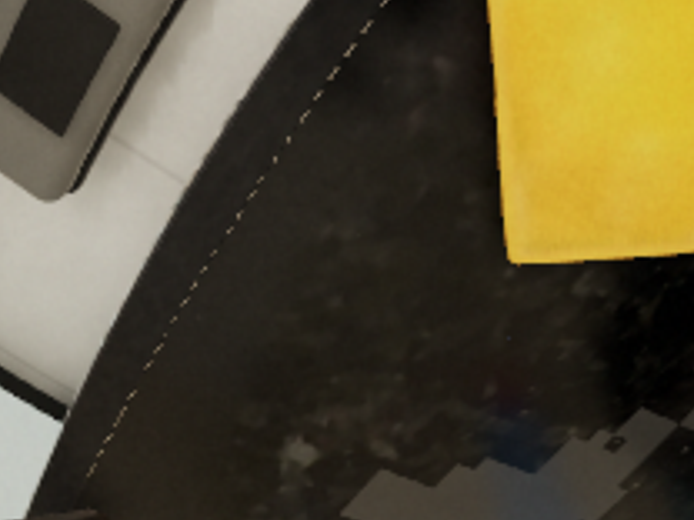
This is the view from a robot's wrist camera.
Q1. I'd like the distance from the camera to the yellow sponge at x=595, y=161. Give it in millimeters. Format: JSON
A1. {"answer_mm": 211}

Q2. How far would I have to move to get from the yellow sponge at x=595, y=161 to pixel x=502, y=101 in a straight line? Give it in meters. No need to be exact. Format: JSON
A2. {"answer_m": 0.04}

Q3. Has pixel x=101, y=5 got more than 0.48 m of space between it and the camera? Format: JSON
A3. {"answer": true}

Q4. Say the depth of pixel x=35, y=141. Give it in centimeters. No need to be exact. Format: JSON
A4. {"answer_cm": 98}

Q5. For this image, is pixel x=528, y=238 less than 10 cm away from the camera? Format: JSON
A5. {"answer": false}

